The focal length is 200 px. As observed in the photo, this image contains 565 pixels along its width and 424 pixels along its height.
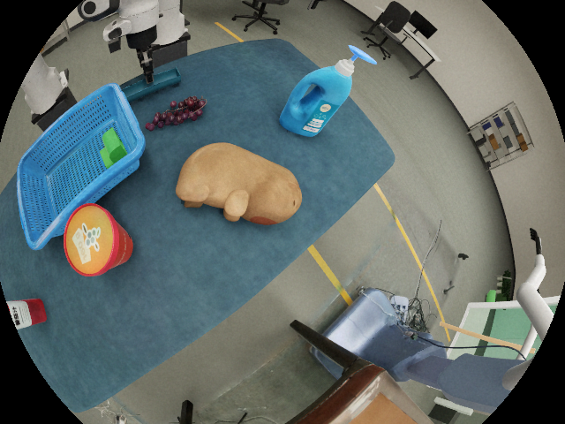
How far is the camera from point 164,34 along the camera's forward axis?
41.0cm

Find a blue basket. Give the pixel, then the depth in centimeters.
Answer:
(120, 101), 28.2 centimeters

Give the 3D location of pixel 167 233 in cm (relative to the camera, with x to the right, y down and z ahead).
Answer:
(-23.2, 4.4, 35.7)

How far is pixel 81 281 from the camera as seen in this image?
0.260 meters

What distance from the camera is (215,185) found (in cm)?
33.3

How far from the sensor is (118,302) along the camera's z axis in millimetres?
285

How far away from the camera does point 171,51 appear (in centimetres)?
49.3

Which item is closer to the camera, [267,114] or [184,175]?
[184,175]

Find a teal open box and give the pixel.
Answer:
[173, 75]

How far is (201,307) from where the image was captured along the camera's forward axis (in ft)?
1.128

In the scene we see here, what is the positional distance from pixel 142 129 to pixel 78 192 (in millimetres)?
225

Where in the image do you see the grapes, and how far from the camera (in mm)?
(177, 118), 391 mm

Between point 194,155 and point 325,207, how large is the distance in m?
0.321

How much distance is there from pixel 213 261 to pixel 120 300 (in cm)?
22.9

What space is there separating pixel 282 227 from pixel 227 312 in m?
0.215

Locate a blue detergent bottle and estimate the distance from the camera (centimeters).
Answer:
[314, 111], 41.5 centimeters

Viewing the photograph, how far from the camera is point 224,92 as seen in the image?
0.479 meters

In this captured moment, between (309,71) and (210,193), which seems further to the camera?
(309,71)

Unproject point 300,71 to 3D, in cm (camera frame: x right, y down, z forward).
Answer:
(6.6, -51.0, 60.0)

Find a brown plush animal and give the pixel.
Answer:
(238, 178)

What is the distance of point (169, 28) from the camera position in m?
0.400

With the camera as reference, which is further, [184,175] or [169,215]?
[169,215]

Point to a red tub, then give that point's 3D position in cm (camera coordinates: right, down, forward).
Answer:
(127,249), at (-28.5, 6.9, 28.7)
